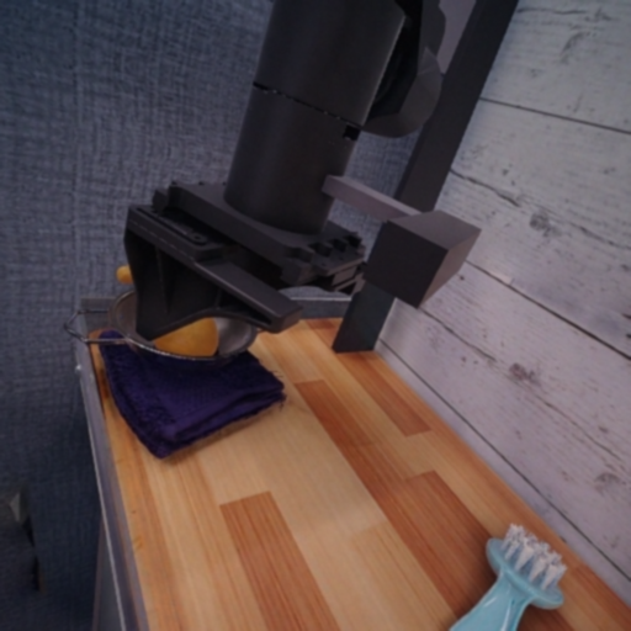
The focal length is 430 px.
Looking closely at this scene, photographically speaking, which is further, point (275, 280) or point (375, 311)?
point (375, 311)

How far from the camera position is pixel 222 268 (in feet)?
0.67

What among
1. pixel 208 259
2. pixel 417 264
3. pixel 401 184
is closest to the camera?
pixel 417 264

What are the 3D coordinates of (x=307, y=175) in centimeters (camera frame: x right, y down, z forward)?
(-0.4, -6.5, 19.7)

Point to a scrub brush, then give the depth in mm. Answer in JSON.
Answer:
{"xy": [530, 577], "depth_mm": 212}

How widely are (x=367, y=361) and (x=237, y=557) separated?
218 millimetres

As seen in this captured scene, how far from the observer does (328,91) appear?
18.0cm

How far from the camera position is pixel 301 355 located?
36.6 centimetres

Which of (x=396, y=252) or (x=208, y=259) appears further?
(x=208, y=259)

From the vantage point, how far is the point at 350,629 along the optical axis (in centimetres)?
18.8

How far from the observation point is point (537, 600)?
20.6 cm

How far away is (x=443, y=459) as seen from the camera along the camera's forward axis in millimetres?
302

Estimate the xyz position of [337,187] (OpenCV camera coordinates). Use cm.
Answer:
(1.0, -6.0, 20.0)

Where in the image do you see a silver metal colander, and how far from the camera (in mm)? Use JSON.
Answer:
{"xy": [123, 303], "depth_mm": 287}

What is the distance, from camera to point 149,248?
23.3cm

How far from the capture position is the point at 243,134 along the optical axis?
200 mm

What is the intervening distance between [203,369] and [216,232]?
0.296ft

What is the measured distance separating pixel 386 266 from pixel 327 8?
104mm

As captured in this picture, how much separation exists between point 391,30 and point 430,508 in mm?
254
